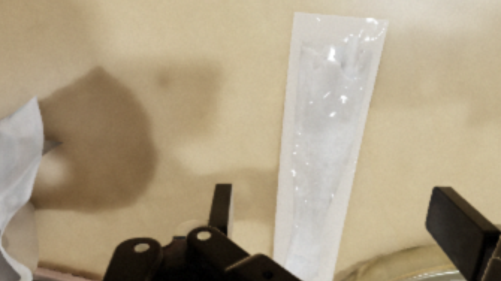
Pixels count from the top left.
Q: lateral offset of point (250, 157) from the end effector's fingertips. 0.035 m to the left, roughly.
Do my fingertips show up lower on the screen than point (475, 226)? No.
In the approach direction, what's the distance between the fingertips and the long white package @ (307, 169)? Close to 0.048 m.
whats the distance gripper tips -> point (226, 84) Around 0.090 m, I'd say.
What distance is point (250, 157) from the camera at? It's 0.231 m away.
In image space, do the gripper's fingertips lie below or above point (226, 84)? The gripper's fingertips appear below point (226, 84) in the 2D image.
